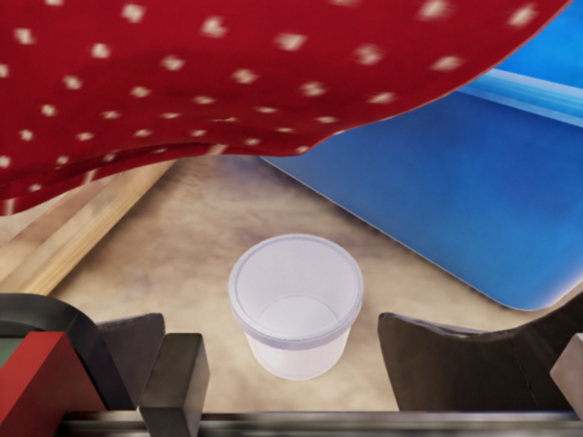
1. How much further from the camera does point (444, 211) appear to be than point (499, 119)?
5.0 cm.
2. Distance of point (140, 48) relative to point (444, 211)?
16.4 cm.
3. What's the range from the camera to point (140, 48)?
8.1 cm.
4. Which sits closer to the camera, point (377, 87) or point (577, 282), in this frame?
Point (377, 87).
5. I'm wondering how far point (337, 4) is from point (577, 282).
18.1 cm.
6. What depth would a depth sensor at the camera report for point (337, 4)?
6.8 cm.
